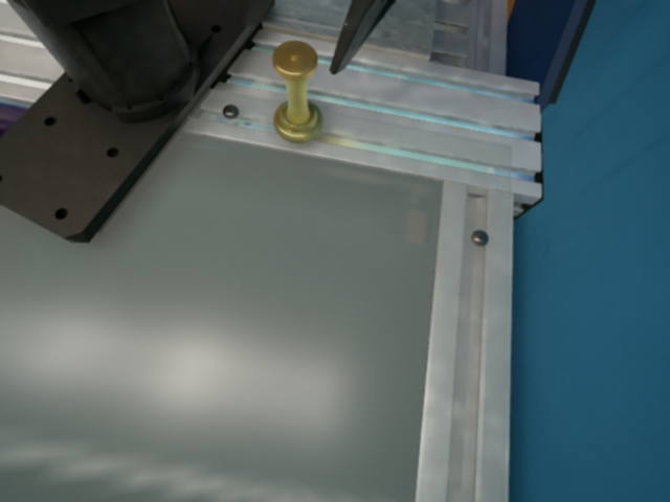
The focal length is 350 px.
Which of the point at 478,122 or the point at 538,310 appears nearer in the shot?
the point at 538,310

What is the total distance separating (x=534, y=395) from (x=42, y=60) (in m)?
0.352

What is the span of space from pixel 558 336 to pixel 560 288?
2.5cm

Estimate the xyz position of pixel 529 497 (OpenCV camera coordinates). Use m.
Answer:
(0.098, 0.125, 0.178)

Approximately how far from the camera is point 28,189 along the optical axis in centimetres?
17.7

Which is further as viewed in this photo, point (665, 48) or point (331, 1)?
point (331, 1)

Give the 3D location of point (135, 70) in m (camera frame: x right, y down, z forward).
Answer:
(-0.095, -0.086, 0.168)

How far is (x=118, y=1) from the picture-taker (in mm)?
131

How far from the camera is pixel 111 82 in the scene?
6.66 inches

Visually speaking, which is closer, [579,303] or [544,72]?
[579,303]

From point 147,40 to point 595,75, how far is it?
8.84 inches

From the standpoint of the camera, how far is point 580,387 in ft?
0.516

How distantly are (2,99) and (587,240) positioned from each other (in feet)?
1.112

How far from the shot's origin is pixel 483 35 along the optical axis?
0.309m

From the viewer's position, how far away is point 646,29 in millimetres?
156

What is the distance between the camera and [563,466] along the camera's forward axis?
0.521 feet

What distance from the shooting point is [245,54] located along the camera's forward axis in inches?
9.13
